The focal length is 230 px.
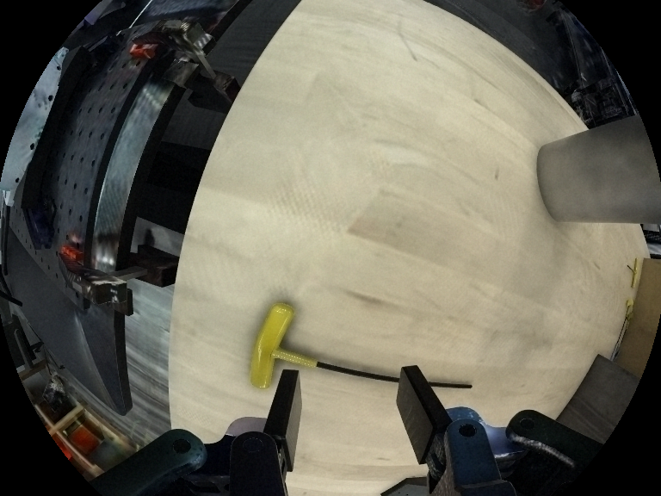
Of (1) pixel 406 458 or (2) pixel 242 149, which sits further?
(1) pixel 406 458

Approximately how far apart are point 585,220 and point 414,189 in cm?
20.5

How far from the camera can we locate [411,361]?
182 mm

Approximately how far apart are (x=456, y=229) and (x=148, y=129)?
26.7 cm

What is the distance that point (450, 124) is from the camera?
0.169m

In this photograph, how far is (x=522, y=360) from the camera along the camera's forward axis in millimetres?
192

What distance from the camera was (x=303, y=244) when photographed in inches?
6.70

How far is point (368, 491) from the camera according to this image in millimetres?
198

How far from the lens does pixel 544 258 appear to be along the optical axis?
184mm

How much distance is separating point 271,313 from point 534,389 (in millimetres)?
382

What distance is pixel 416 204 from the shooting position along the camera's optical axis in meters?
0.172

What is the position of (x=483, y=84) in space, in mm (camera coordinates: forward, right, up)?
(167, 164, 175)

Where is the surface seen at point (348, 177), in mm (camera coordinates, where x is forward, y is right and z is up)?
(168, 13, 53)

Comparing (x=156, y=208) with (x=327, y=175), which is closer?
(x=327, y=175)

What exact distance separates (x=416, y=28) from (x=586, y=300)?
446 millimetres

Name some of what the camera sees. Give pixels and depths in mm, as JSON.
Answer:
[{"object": "thin yellow wrench", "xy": [275, 328], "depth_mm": 160}]

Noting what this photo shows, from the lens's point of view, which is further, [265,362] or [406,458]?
[406,458]

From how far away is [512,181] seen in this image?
0.176 m
